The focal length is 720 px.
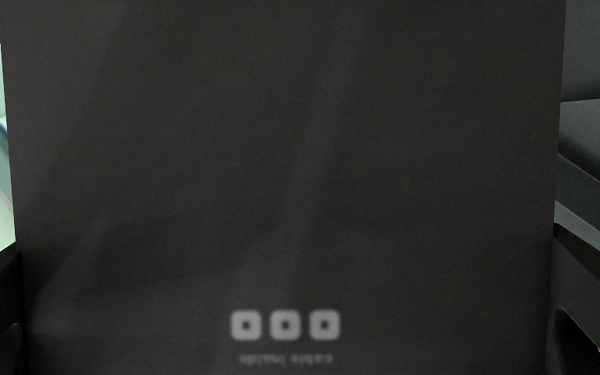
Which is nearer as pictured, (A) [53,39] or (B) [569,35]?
(A) [53,39]

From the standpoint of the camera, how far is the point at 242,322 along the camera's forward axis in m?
0.118

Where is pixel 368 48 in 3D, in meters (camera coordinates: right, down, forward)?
(0.010, -0.021, 0.110)

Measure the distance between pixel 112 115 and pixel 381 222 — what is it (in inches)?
1.79

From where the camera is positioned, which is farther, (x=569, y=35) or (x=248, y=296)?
(x=569, y=35)

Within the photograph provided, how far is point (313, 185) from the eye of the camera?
114 mm

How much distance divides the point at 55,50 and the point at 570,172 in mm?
199

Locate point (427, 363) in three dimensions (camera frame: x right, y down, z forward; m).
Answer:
(0.021, 0.029, 0.119)

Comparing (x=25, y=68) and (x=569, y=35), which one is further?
(x=569, y=35)

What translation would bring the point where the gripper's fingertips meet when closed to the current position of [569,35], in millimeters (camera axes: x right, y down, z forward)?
(101, -68, 138)

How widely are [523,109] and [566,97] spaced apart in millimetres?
168

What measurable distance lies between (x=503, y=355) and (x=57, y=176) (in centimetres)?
7.8

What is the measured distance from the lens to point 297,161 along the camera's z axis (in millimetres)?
113

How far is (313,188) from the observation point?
11.4 cm

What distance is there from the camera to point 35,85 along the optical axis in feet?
0.365

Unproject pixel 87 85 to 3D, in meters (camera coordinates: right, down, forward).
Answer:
(-0.033, -0.016, 0.111)

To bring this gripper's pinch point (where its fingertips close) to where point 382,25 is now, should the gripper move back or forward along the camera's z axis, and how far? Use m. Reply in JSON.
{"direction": "back", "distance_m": 0.018}

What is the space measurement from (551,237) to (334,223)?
35 mm

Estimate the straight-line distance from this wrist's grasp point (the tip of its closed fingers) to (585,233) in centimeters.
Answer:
17.8

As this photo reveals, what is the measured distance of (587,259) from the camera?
4.13 inches

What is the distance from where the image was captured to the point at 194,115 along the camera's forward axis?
0.112 meters

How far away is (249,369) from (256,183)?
0.031 meters

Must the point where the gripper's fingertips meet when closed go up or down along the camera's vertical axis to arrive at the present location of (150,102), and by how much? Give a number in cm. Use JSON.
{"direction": "up", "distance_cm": 2.5}

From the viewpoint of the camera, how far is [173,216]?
11.5cm

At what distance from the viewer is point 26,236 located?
115 millimetres
